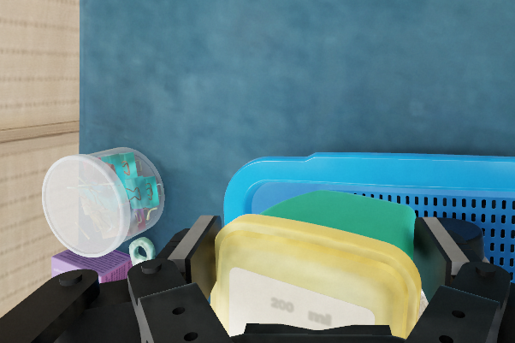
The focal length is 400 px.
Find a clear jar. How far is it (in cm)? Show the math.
Pixel: (149, 201)
Endpoints: (116, 148), (149, 227)
Apparent size = √((149 - 116)² + (227 - 148)²) = 86 px
Actual size ≈ 9.0 cm
Depth = focal length × actual size / apparent size = 400 × 9.0 / 86 = 41.9 cm
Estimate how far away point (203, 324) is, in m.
0.076
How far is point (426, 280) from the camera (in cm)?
13.3
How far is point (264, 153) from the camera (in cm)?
38.3
